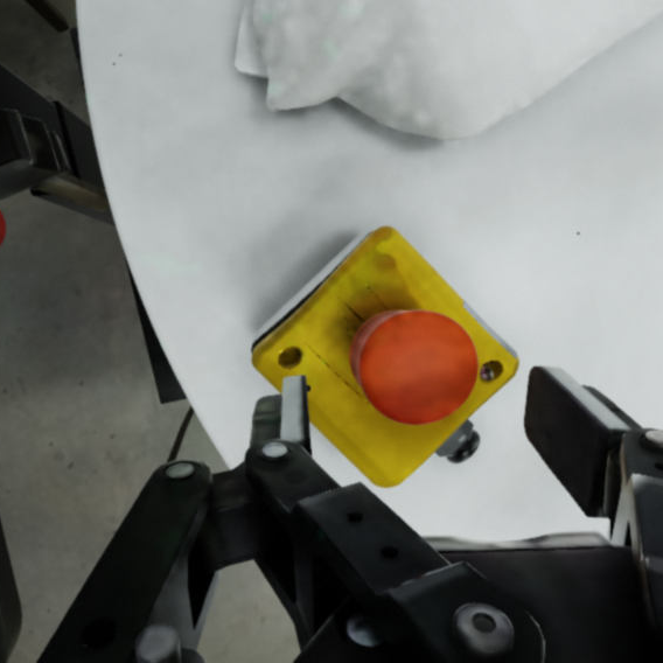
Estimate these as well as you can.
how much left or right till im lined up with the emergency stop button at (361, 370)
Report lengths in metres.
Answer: 0.011 metres left
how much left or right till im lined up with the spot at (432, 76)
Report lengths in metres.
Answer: 0.020 metres right
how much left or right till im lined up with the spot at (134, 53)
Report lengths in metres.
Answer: 0.107 metres left
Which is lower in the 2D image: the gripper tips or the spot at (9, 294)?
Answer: the gripper tips
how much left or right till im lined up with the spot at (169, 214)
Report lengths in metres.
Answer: 0.090 metres left
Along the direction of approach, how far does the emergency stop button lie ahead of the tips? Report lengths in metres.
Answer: 0.020 metres
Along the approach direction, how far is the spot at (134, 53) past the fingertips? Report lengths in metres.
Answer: 0.156 metres
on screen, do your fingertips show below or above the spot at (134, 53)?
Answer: below
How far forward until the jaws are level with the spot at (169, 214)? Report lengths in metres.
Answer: 0.133 metres
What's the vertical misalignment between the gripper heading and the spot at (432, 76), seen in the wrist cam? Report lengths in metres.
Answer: 0.089 metres up
